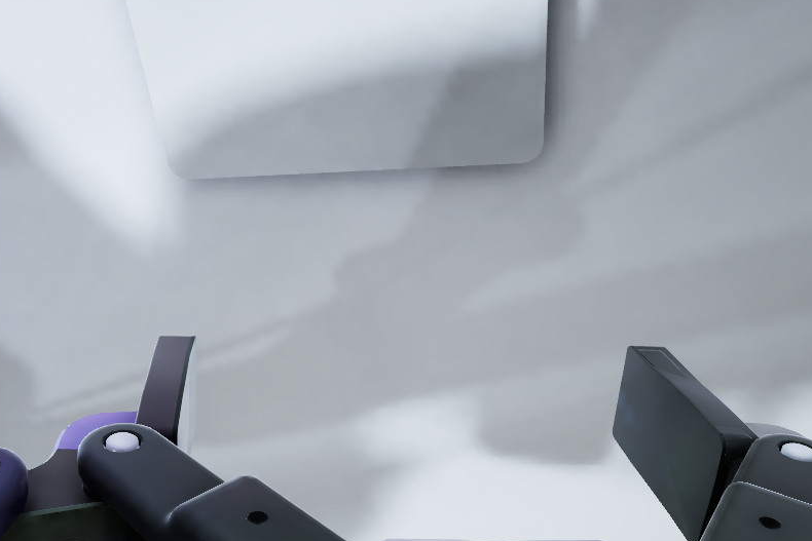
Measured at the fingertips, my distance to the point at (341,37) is 9.9 cm.
